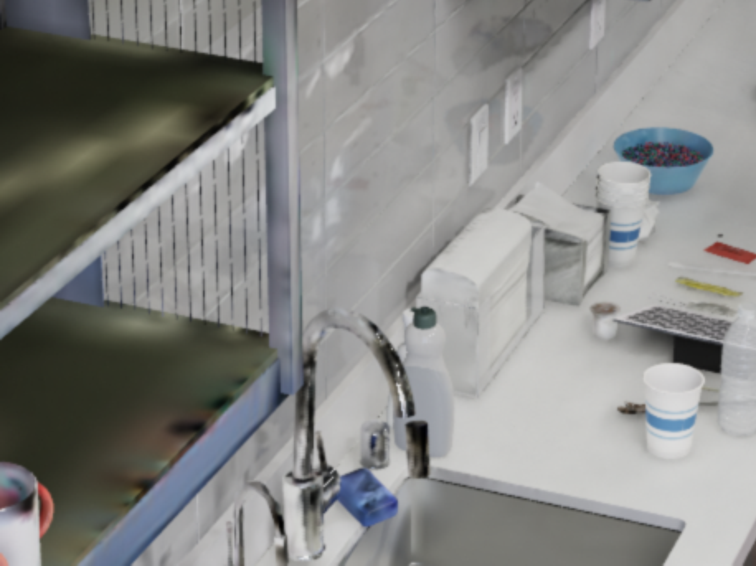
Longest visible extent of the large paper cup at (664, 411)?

Roughly 0.14 m

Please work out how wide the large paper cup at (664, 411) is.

Roughly 0.07 m

